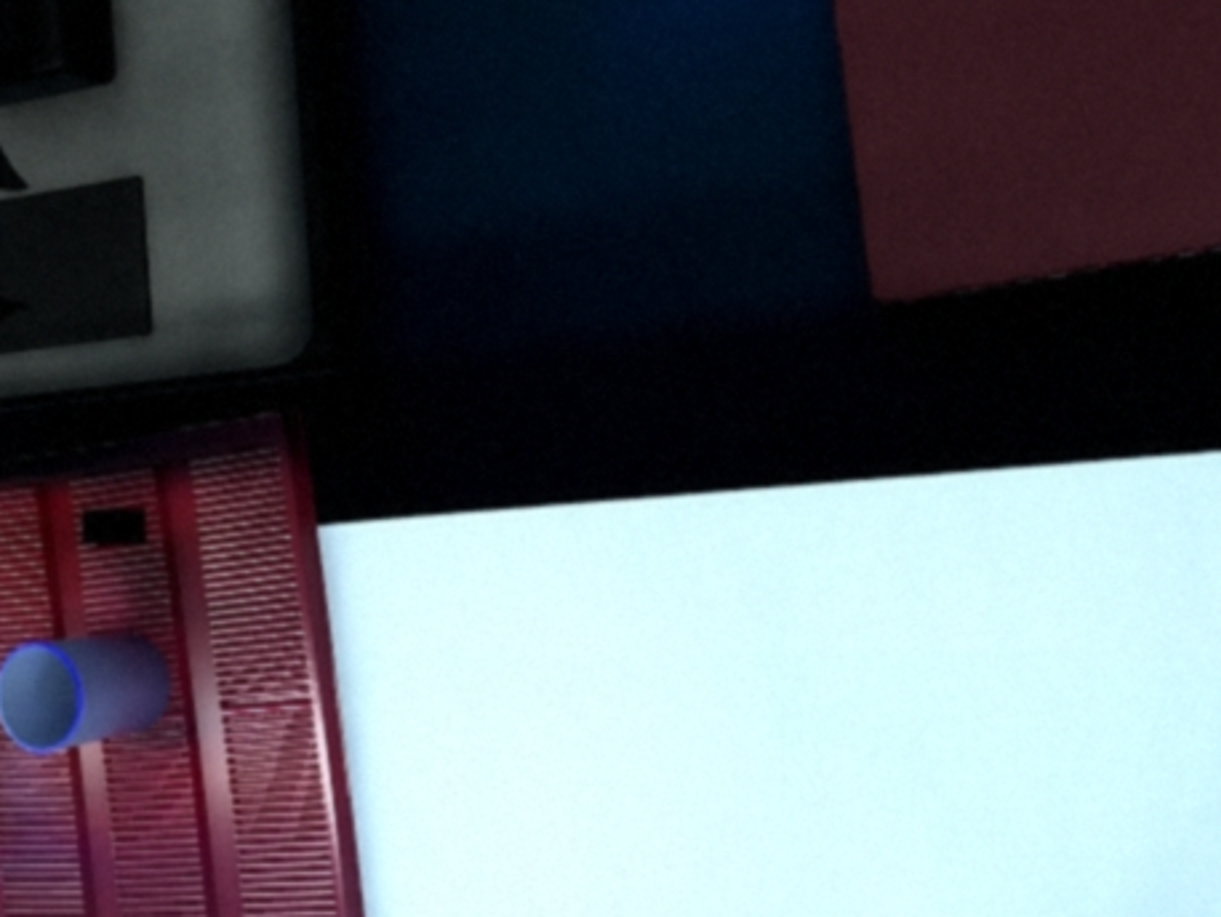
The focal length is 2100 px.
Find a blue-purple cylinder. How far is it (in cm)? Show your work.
Pixel: (49, 707)
Edge pixels: (76, 637), (89, 743)
Size in the image = √((89 − 76)² + (743 − 637)²) = 107 px
Physical size ≈ 6.2 cm
Depth = focal length × physical size ÷ size in the image = 2100 × 6.2 ÷ 107 = 121.7 cm
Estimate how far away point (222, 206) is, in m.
1.924
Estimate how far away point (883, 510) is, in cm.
105.8
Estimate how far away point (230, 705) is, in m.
1.254
